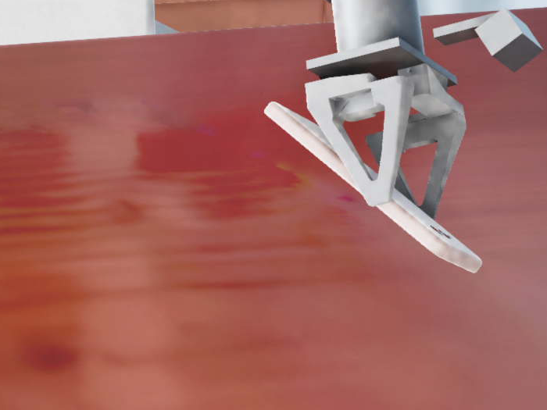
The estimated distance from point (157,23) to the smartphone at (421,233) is 1.08 m.
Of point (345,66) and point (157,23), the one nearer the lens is point (345,66).
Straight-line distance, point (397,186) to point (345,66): 0.10 m.
